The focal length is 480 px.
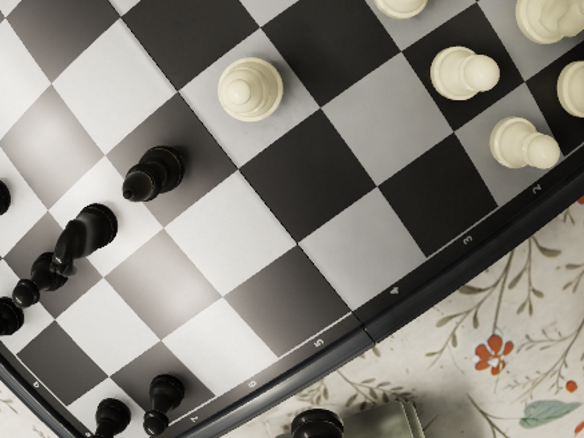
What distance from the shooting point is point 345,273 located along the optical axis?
0.466 ft

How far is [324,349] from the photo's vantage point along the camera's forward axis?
0.488ft

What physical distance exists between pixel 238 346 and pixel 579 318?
5.43 inches

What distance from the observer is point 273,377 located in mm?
153

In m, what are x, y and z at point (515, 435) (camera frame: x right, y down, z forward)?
(0.102, 0.101, 0.189)

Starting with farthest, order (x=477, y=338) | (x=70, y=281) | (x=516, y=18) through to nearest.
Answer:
(x=477, y=338)
(x=70, y=281)
(x=516, y=18)

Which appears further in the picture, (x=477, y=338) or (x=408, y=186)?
(x=477, y=338)

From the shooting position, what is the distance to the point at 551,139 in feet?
0.356

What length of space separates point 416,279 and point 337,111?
0.185ft

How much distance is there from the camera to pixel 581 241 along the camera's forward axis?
16.2 cm

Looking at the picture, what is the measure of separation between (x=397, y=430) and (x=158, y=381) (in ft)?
0.281

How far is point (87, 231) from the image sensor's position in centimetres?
12.1

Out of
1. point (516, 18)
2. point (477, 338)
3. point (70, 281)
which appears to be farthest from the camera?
point (477, 338)

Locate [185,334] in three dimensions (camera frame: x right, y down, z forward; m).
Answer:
(-0.034, 0.037, 0.148)

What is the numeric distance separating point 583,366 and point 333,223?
0.140 m

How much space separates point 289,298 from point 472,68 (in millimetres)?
84

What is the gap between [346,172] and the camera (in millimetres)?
133

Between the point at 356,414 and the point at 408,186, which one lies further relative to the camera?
the point at 356,414

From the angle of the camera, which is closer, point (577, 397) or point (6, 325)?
point (6, 325)

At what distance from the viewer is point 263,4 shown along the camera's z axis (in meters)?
0.120

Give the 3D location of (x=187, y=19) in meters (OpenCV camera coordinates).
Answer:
(-0.029, -0.054, 0.121)

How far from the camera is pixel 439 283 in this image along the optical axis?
0.140 metres
